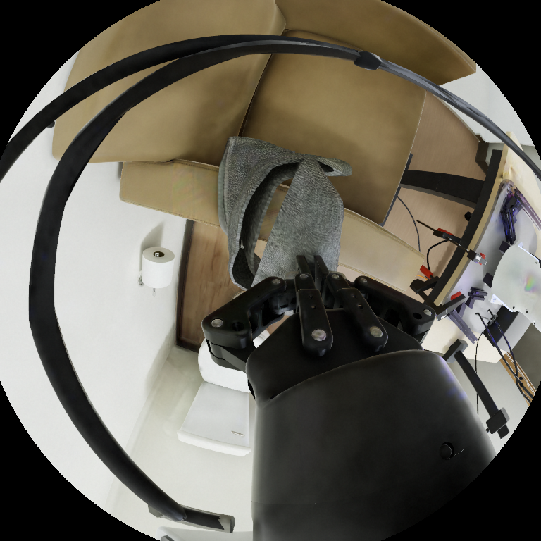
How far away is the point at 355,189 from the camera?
1.684 ft

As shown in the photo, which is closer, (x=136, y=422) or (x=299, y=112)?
(x=299, y=112)

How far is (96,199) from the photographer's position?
318 millimetres

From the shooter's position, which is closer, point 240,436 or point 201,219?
point 201,219

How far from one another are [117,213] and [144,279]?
10.56 inches

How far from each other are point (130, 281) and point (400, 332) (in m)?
0.758

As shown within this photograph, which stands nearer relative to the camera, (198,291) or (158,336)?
(158,336)

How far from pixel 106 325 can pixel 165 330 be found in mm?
694

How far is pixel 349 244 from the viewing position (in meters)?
0.359

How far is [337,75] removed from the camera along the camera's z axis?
352mm

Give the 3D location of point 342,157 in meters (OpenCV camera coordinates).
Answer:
(0.198, -0.311, 0.469)

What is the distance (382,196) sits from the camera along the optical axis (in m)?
0.515

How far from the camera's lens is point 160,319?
0.985 meters

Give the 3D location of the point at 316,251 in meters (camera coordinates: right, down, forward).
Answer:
(0.039, -0.016, 0.167)

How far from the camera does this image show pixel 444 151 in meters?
0.752

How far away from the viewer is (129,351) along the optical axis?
665 millimetres

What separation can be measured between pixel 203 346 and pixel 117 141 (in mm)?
894
